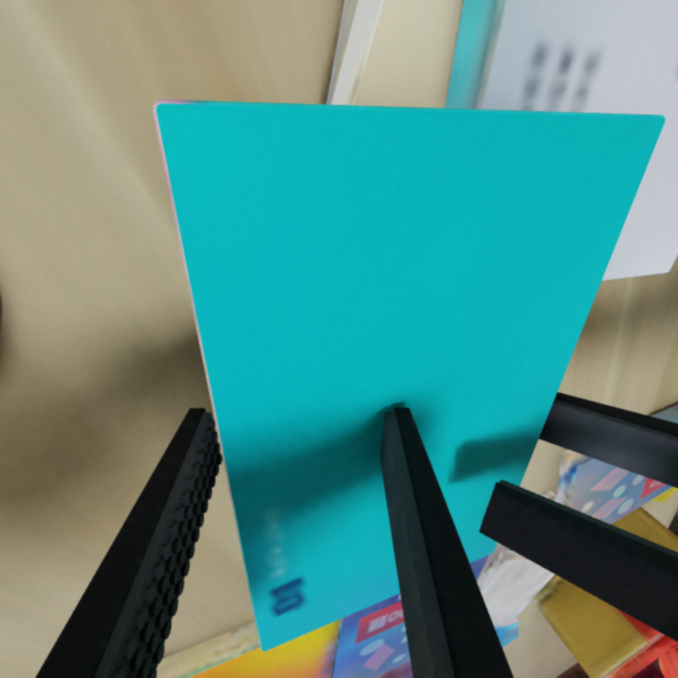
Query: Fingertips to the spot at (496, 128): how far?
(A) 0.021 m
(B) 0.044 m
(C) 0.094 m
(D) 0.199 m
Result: C
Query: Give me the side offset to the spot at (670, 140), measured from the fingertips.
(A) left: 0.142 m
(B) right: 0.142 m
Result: B
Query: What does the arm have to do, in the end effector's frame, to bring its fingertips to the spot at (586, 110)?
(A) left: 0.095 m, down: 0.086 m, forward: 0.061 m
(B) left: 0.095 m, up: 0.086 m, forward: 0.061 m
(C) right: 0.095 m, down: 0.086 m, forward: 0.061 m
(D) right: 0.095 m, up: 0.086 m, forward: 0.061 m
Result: D
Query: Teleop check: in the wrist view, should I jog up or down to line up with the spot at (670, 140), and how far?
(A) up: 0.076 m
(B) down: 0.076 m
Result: A
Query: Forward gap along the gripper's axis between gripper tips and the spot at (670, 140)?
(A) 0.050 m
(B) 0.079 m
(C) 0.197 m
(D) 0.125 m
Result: B
